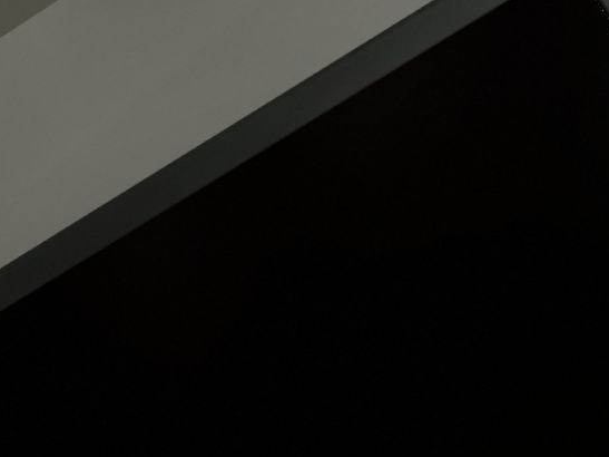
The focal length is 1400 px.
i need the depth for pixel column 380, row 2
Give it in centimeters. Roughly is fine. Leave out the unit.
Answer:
19
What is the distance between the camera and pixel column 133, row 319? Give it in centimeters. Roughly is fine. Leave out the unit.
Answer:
18
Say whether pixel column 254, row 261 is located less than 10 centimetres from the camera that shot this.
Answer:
no
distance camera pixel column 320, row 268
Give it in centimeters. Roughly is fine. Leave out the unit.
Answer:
17
